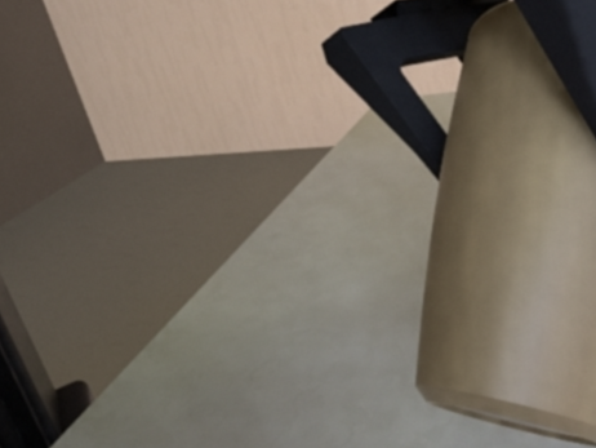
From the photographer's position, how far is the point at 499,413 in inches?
6.43

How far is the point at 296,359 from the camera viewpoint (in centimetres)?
36.6

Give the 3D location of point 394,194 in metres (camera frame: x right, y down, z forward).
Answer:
(0.066, -0.020, 0.502)

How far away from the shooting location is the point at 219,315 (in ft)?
1.391

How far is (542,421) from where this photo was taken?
0.160 meters

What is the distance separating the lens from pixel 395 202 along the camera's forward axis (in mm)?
491

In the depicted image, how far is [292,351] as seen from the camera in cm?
37.3

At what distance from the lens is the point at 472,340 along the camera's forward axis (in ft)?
0.549

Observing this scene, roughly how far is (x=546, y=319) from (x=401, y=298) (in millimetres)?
225

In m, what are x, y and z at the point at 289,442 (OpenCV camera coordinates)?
(-0.001, 0.087, 0.317)

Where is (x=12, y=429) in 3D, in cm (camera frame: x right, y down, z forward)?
(-25.8, 18.7, 77.9)

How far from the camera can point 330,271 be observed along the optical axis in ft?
1.416

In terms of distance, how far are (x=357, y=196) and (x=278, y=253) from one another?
0.078 m

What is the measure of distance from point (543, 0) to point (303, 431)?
0.725 feet

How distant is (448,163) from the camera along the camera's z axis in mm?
192

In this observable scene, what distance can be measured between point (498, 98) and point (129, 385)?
10.57 inches
